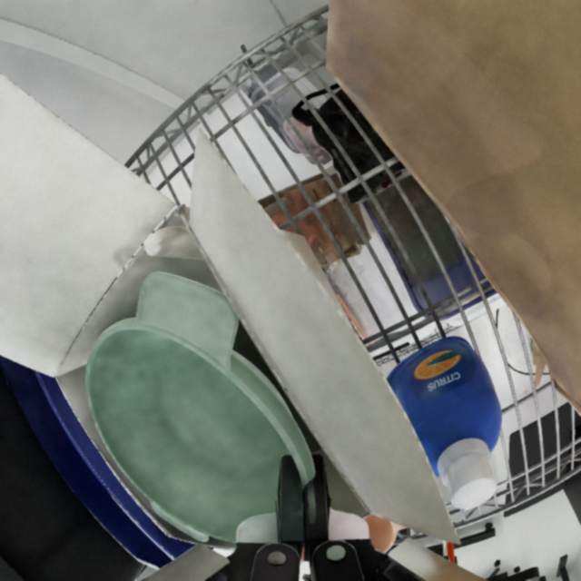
The green bowl located at 159,418 — depth?
Answer: The depth is 14.2 centimeters.
Estimate the distance between the camera and the surface at 241,493.
Answer: Roughly 12.4 centimeters.
Depth estimate for the surface at 95,339, please.
Answer: I'd estimate 12.3 centimeters.
Between the surface at 108,439 and the surface at 517,206, which is nearer the lens?
Answer: Going with the surface at 517,206.
Seen from the camera, which is farther off, the surface at 245,355 or the surface at 229,325?
Answer: The surface at 245,355 is the more distant one.
what is distance of the surface at 8,286 to the camera
Answer: 7.5 centimeters.
